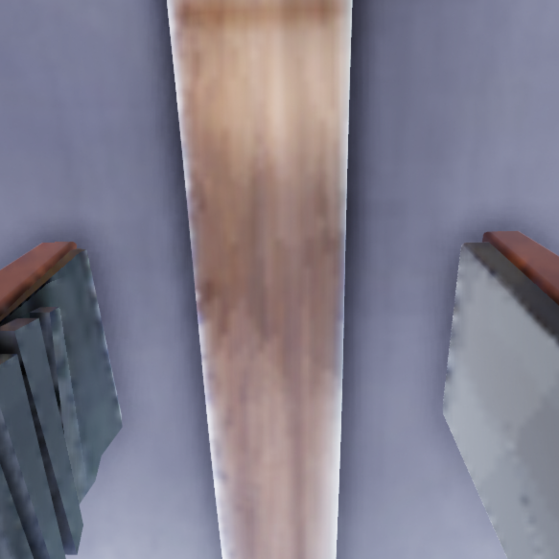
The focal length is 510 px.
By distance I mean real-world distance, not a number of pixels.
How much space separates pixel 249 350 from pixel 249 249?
13mm

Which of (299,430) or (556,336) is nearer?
(556,336)

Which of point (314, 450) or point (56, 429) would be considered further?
point (314, 450)

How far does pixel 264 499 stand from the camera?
72 millimetres

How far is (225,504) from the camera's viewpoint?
0.077 m

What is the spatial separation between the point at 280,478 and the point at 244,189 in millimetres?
40

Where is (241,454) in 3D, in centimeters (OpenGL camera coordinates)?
(-0.5, -2.4, -7.0)

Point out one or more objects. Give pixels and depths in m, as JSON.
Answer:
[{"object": "cane stick", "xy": [262, 260], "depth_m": 0.057}]

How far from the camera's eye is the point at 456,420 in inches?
2.57

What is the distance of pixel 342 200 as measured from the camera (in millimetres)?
61

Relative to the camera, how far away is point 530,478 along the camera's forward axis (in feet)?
0.148

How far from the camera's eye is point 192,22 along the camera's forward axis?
5.0 cm

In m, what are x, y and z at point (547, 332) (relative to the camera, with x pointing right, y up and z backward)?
(0.022, -0.004, -0.042)

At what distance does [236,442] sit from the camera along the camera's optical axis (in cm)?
6.9

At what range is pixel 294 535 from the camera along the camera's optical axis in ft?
0.246

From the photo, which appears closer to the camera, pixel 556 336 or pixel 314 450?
pixel 556 336

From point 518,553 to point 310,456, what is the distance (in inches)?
1.13
